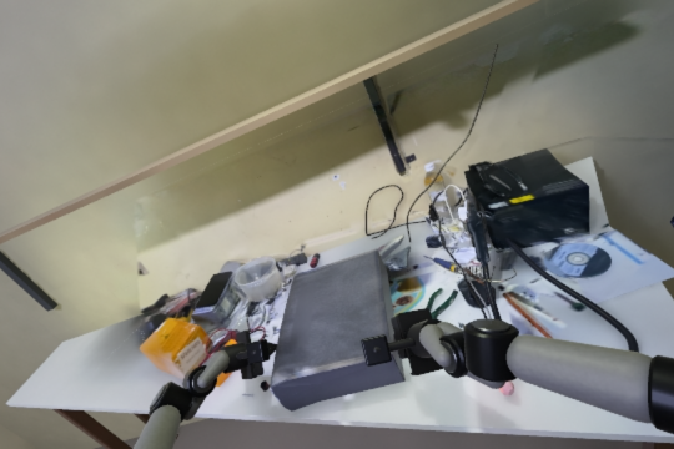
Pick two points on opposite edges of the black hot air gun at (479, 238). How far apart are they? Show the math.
True size ~ 18.1 cm
Edges: (466, 195), (487, 264)
Size in pixels = sqrt((487 - 466)**2 + (264 - 195)**2) = 72 px
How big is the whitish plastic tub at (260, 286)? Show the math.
True size ~ 13.5 cm
Edges: (246, 293), (275, 263)
Size in pixels = sqrt((275 - 246)**2 + (293 - 263)**2) = 42 px
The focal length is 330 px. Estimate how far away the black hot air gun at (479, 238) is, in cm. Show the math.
Distance = focal length * true size / size in pixels = 330 * 18.1 / 72 = 83.0 cm
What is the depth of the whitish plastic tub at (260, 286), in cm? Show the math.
Distance = focal length * true size / size in pixels = 330 * 13.5 / 42 = 106.1 cm
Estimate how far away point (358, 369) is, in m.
0.643
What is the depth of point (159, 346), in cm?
94.9
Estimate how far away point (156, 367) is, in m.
1.025
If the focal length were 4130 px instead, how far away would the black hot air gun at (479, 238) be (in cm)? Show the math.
Distance = focal length * true size / size in pixels = 4130 * 18.1 / 72 = 1038.2 cm
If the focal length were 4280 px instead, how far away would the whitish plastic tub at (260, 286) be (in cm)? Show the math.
Distance = focal length * true size / size in pixels = 4280 * 13.5 / 42 = 1375.7 cm
